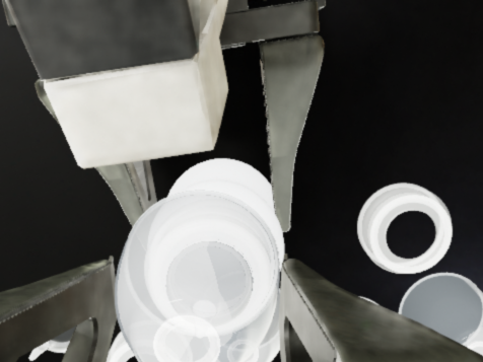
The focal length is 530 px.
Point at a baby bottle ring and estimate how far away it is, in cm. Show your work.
Pixel: (405, 197)
Opposite edges: (357, 228), (451, 228)
Size in pixels = 451 - 357 = 94 px
True size: about 4.3 cm
Distance from the camera = focal length * true size / size in pixels = 530 * 4.3 / 94 = 24.2 cm
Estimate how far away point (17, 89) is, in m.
0.25
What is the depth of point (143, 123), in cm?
10.1
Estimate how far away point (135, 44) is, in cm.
9.1
